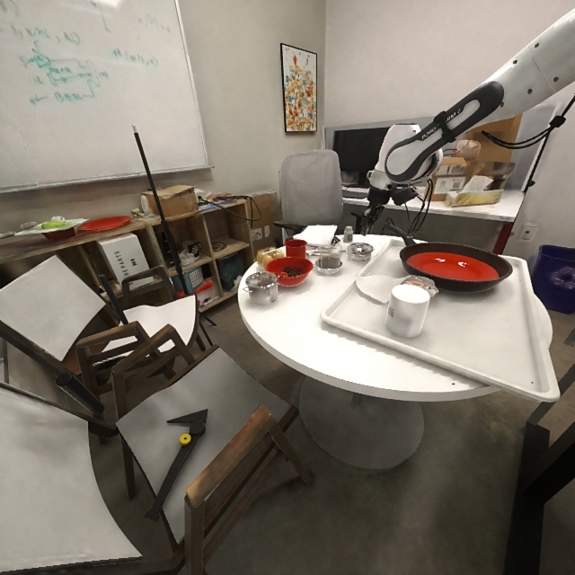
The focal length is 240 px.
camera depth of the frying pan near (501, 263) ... 0.765 m
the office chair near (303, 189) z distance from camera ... 1.831 m
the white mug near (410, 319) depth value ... 0.543 m
